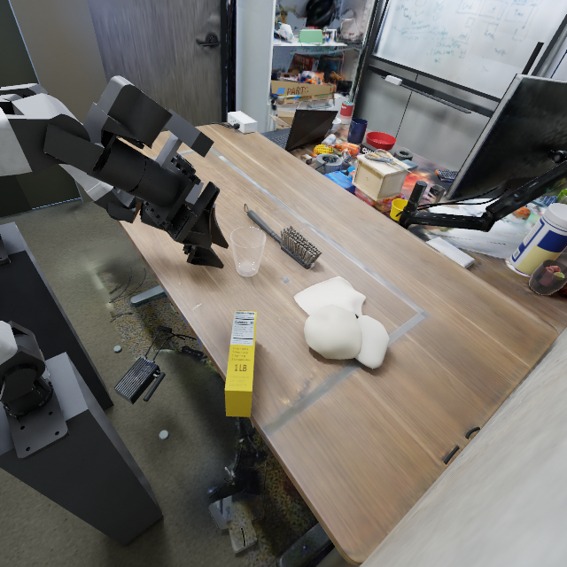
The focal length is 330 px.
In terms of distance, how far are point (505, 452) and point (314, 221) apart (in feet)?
2.671

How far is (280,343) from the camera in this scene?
2.337ft

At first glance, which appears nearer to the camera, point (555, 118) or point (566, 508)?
point (566, 508)

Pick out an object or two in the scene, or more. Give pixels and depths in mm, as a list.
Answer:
- translucent cup (247, 252): 770 mm
- sugar box (243, 360): 564 mm
- black laptop (298, 136): 1514 mm
- navy cup (359, 125): 1659 mm

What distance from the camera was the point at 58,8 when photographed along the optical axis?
176.8 cm

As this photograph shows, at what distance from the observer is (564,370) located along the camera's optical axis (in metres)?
0.436

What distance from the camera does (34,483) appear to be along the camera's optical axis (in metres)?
0.611

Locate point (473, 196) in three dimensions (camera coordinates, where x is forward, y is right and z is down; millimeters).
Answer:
(1144, 651, -299)

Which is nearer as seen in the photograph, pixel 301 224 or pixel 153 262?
pixel 153 262

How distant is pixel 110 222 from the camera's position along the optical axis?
2.327 metres

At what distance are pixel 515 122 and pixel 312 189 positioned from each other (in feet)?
2.012

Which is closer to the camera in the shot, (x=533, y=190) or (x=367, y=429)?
(x=367, y=429)

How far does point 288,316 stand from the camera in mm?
766

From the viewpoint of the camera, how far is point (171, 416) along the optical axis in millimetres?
1436

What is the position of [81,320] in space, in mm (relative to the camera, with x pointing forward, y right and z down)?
(1736, -1047, 191)

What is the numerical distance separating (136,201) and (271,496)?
3.800 ft

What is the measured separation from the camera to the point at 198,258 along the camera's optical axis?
78.2 centimetres

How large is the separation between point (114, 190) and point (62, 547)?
120.4cm
